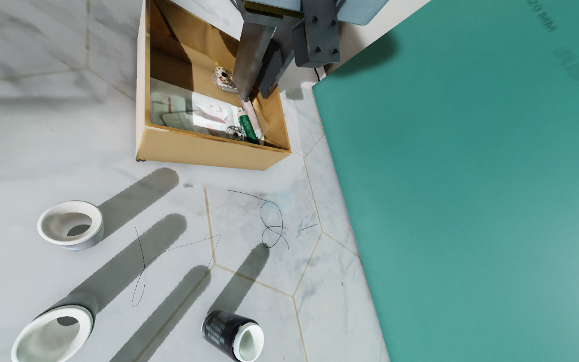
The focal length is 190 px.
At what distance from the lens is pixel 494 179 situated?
0.220m

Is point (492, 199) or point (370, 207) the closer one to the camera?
point (492, 199)

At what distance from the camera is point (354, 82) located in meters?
0.331

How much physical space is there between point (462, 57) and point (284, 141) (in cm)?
25.5

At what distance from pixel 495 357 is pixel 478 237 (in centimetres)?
12.9

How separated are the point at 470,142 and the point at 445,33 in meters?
0.151

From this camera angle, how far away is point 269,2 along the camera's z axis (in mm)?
111

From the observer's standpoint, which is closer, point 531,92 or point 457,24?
point 531,92

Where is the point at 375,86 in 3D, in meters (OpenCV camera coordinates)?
(0.138, -0.151, 0.309)

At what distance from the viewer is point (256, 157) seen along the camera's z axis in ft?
0.628

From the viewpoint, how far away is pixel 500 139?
21.9 cm

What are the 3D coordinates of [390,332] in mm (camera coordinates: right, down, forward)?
(146, 219, 277)

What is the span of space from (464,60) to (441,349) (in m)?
0.364

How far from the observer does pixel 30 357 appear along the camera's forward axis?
0.066m

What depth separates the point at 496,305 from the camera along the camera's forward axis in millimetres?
214

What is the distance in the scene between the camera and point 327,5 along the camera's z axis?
4.70 inches

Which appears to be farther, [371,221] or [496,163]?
[371,221]
